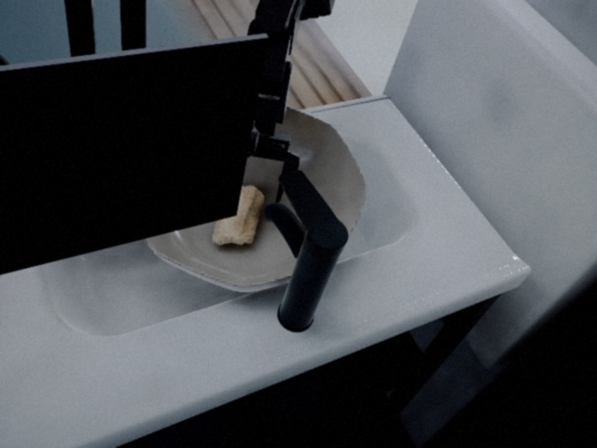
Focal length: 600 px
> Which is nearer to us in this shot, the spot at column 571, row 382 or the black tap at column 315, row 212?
the black tap at column 315, row 212
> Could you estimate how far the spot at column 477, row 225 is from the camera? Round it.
3 ft
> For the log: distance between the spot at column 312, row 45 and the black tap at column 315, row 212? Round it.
7 ft
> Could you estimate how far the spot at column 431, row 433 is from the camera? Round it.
5 ft
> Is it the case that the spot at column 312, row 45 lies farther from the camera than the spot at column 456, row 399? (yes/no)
yes
